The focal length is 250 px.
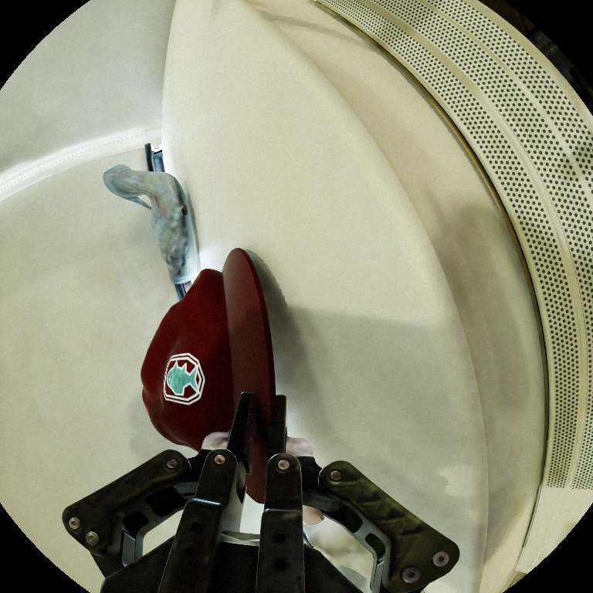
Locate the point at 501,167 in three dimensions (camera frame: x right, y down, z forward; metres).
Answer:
(0.166, -0.104, 0.134)

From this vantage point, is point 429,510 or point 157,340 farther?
point 157,340

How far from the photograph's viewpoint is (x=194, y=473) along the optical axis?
0.071m

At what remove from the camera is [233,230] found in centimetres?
17.7

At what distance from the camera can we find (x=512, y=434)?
0.103 meters

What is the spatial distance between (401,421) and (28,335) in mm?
568

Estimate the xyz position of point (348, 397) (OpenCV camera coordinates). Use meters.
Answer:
(0.025, 0.049, 0.112)

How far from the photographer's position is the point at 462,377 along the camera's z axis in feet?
0.192

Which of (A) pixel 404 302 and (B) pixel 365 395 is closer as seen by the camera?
(A) pixel 404 302

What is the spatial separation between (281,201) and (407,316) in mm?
74

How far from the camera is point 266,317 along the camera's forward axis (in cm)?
11.0

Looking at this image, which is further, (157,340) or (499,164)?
(157,340)

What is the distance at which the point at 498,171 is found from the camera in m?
0.138

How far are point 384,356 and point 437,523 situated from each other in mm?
103

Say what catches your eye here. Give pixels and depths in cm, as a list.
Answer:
- grey cloth [174, 201]: 26.5 cm

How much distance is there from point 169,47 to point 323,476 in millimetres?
561

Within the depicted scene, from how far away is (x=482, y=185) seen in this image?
6.24 inches

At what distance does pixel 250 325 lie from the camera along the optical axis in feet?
0.408
